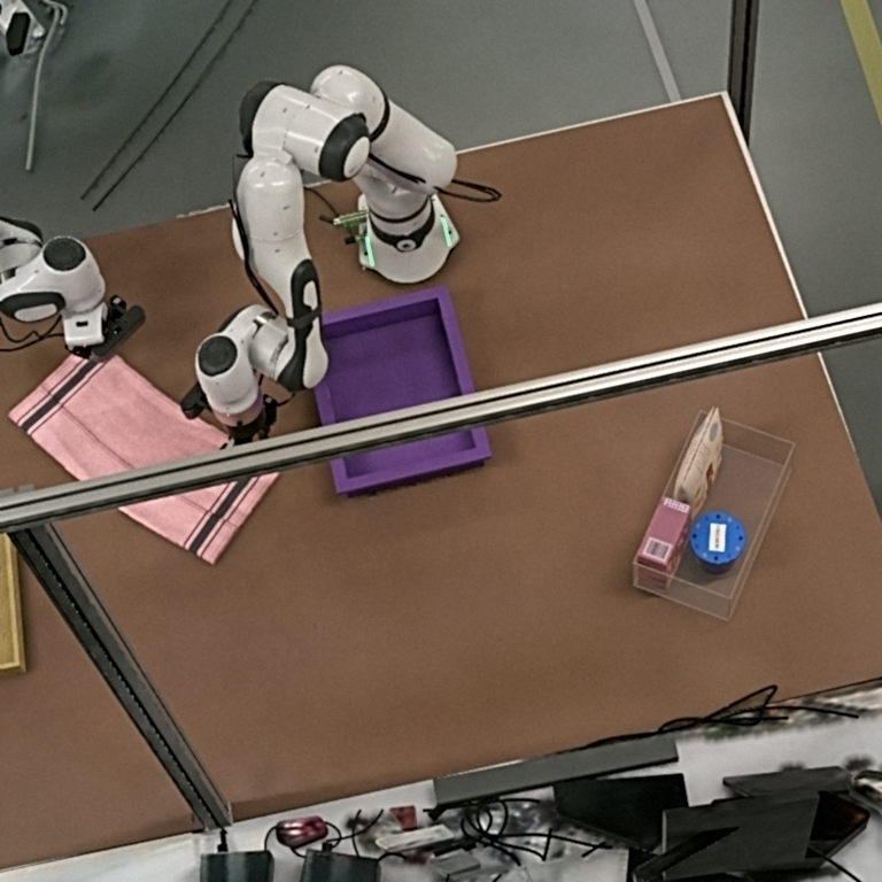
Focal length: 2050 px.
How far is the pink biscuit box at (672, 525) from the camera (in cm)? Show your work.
Physical size ≈ 12.1 cm
Edge pixels: (654, 568), (682, 503)
Apparent size = sqrt((682 - 654)^2 + (568 - 503)^2) = 71 px
Depth = focal length * physical size / apparent size = 2050 * 12.1 / 71 = 349.4 cm
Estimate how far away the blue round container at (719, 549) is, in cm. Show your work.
Physical size ≈ 10.4 cm
Edge pixels: (699, 566), (731, 515)
Apparent size = sqrt((731 - 699)^2 + (566 - 515)^2) = 60 px
Depth = focal length * physical size / apparent size = 2050 * 10.4 / 60 = 355.3 cm
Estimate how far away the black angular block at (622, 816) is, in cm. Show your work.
Physical size ≈ 10.4 cm
Edge pixels: (619, 777), (624, 842)
Apparent size = sqrt((624 - 619)^2 + (842 - 777)^2) = 65 px
Depth = focal length * physical size / apparent size = 2050 * 10.4 / 65 = 328.0 cm
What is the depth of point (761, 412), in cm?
361.3
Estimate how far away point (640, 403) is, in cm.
364.3
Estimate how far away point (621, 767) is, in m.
3.325
